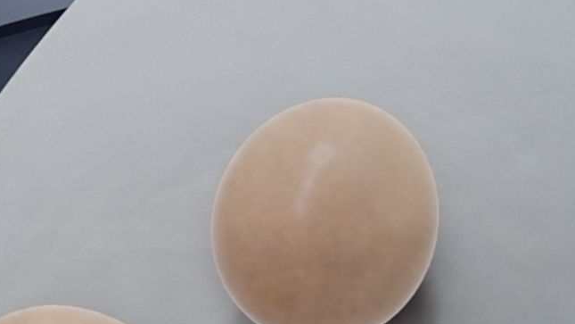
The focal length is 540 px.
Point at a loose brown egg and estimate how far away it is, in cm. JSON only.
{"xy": [322, 258], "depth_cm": 7.3}
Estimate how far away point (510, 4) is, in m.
0.245
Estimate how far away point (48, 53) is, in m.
0.226
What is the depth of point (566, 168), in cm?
13.8
